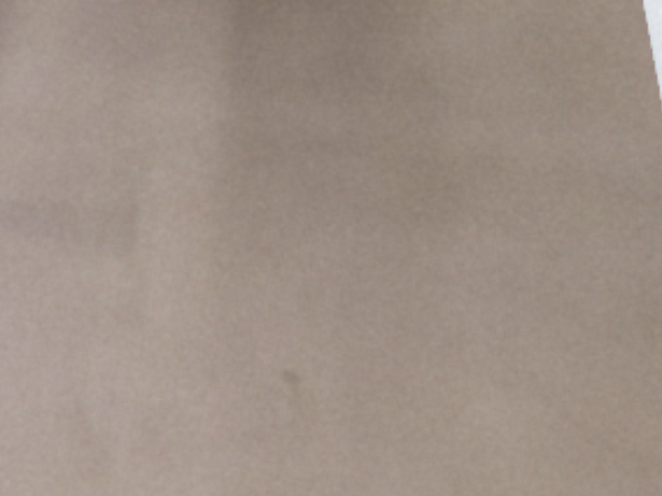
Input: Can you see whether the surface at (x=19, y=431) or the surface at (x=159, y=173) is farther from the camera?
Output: the surface at (x=159, y=173)
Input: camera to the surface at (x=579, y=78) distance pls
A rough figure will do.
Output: 80cm
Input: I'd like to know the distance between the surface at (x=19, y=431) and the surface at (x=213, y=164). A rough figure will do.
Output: 18cm
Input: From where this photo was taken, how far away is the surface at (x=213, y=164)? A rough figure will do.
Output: 72cm
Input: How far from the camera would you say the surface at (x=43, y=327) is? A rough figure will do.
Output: 65cm
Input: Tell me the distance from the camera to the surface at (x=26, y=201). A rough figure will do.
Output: 69cm
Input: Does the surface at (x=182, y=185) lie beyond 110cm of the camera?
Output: no
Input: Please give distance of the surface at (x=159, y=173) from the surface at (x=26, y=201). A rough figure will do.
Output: 7cm
